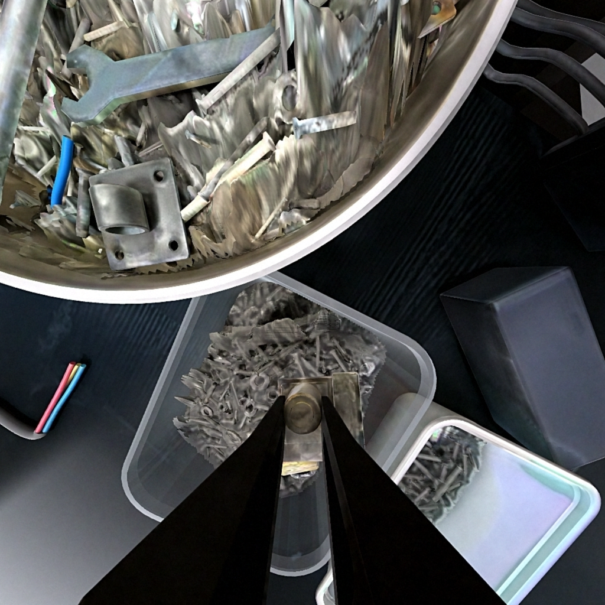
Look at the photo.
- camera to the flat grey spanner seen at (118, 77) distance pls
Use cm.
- It's about 7cm away.
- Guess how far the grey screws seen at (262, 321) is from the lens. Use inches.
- I'd estimate 7in.
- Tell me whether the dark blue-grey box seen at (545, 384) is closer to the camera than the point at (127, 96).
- nope
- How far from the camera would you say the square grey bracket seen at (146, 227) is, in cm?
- Around 8cm.
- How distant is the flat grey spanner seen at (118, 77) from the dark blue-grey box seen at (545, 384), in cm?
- Approximately 25cm.
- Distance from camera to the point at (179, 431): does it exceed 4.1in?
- yep
